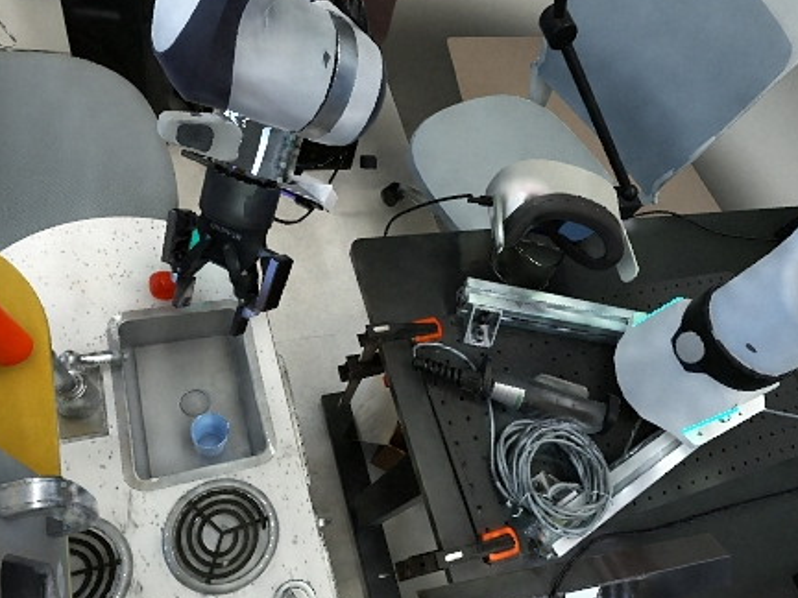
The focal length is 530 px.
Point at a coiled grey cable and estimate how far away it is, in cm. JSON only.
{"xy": [603, 480], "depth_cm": 60.1}
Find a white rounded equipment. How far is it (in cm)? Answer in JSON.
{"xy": [542, 207], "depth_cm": 61.5}
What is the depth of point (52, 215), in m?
0.858
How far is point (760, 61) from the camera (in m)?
1.004
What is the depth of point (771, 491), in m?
0.736
